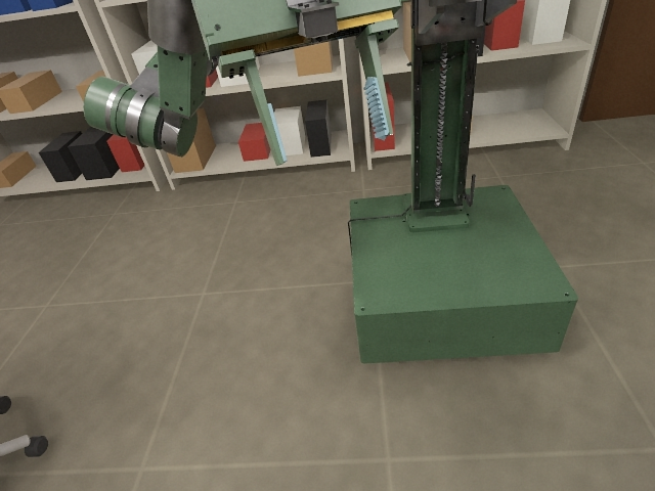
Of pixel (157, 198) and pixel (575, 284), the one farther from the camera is pixel (157, 198).
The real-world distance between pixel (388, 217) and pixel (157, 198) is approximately 1.31 meters.
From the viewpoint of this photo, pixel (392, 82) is 2.09 meters away.
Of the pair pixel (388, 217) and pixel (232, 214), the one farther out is pixel (232, 214).
